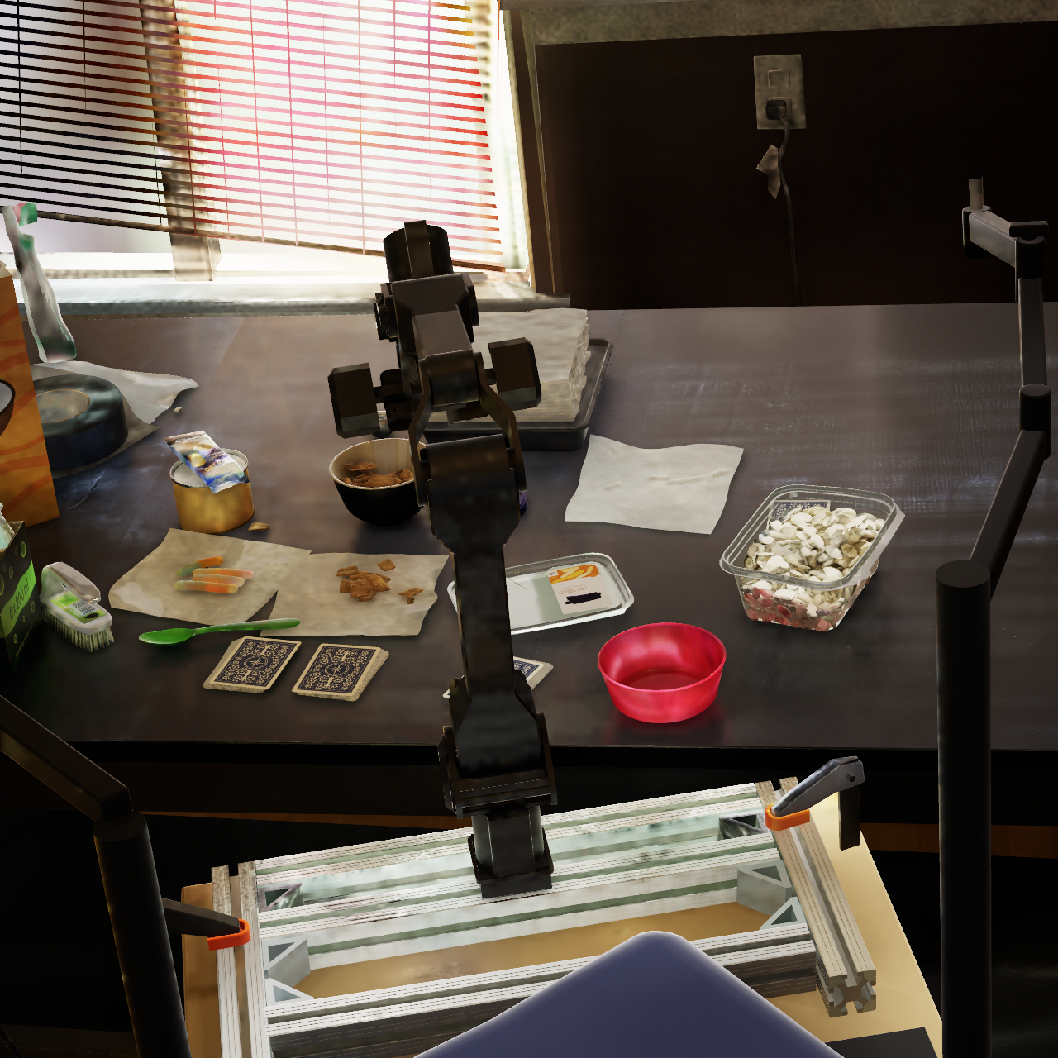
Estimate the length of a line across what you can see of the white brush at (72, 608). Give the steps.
Actual span ≈ 10.1 cm
Edges: (52, 563), (92, 651)
Span in the image = √((92 − 52)² + (651 − 563)²) = 97 px
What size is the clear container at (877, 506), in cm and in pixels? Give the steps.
Actual span ≈ 13.3 cm
Edges: (754, 512), (863, 587)
Span in the image = √((863 − 754)² + (587 − 512)²) = 132 px
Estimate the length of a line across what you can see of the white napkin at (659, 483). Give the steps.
Actual span ≈ 16.5 cm
Edges: (580, 476), (728, 490)
Span in the image = √((728 − 580)² + (490 − 476)²) = 149 px
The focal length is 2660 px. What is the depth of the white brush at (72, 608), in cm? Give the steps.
Distance = focal length × actual span / span in the image = 2660 × 10.1 / 97 = 277.0 cm
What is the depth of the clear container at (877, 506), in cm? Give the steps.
Distance = focal length × actual span / span in the image = 2660 × 13.3 / 132 = 268.0 cm
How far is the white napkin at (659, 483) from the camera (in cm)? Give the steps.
Distance = focal length × actual span / span in the image = 2660 × 16.5 / 149 = 294.6 cm
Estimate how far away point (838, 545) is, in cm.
262.5
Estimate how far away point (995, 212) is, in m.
3.70
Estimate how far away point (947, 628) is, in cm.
171.9
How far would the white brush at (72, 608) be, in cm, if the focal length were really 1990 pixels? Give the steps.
Distance = focal length × actual span / span in the image = 1990 × 10.1 / 97 = 207.2 cm
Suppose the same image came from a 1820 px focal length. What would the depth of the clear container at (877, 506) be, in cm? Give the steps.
Distance = focal length × actual span / span in the image = 1820 × 13.3 / 132 = 183.4 cm
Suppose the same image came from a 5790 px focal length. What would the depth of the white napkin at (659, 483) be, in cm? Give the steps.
Distance = focal length × actual span / span in the image = 5790 × 16.5 / 149 = 641.2 cm
